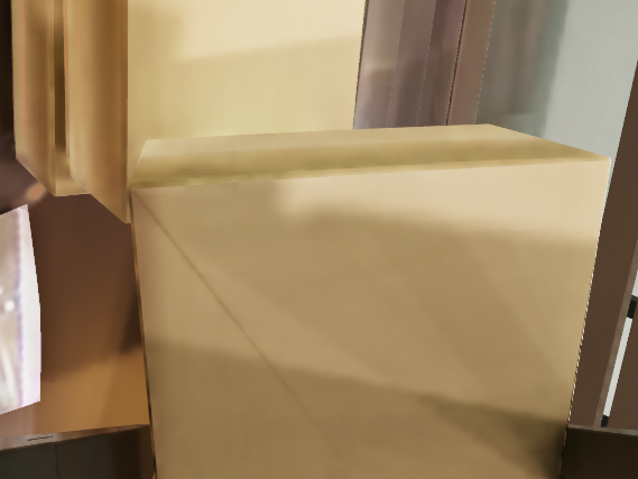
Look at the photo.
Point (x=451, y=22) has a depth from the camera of 85 cm.
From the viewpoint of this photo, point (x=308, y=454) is 15 cm away.
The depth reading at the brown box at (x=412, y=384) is 15 cm.
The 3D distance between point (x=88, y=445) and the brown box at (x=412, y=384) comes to 6 cm.
